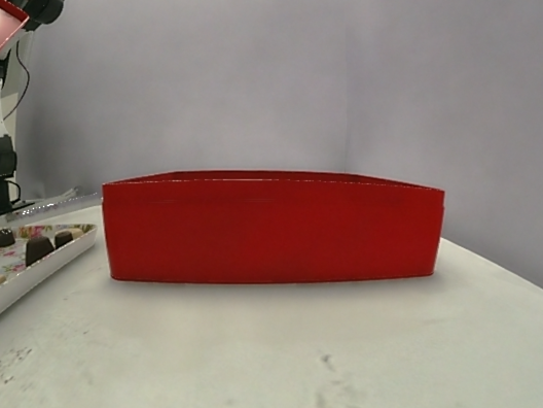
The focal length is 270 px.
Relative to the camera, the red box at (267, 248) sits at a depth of 16.4cm.
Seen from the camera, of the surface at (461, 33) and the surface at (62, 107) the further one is the surface at (62, 107).
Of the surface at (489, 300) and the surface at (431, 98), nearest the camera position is the surface at (489, 300).
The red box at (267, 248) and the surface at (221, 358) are 7.8cm apart.
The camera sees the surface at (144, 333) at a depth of 10.8cm.
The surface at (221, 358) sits 9.7cm from the camera.
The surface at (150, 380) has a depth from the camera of 7.9cm.
